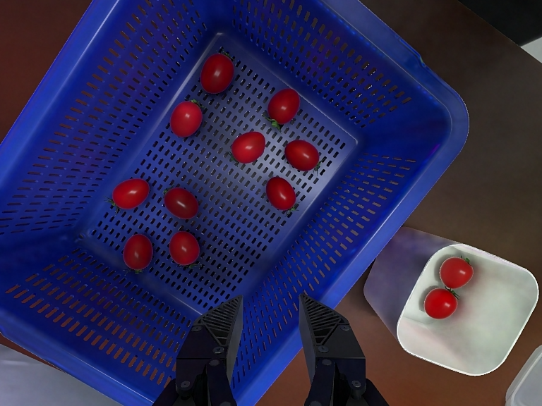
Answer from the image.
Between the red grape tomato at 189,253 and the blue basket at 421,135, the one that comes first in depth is the blue basket.
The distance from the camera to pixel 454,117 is 0.20 m.
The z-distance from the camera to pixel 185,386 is 0.12 m.
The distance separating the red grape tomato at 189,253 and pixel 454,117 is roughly 0.26 m.
